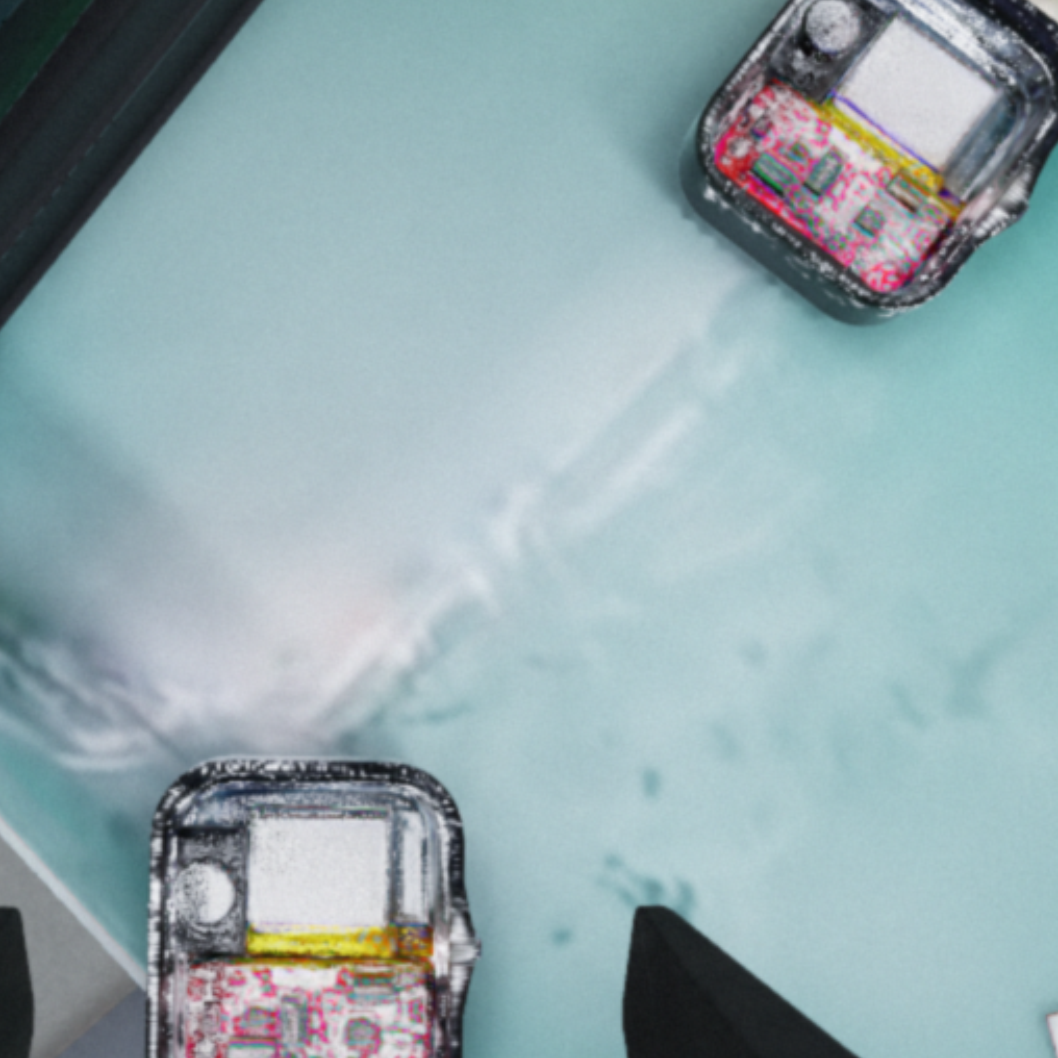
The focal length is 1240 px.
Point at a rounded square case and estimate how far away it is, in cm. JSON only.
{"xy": [298, 990], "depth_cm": 15.1}
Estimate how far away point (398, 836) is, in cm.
15.7
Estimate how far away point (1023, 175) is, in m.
0.154
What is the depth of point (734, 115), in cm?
16.3
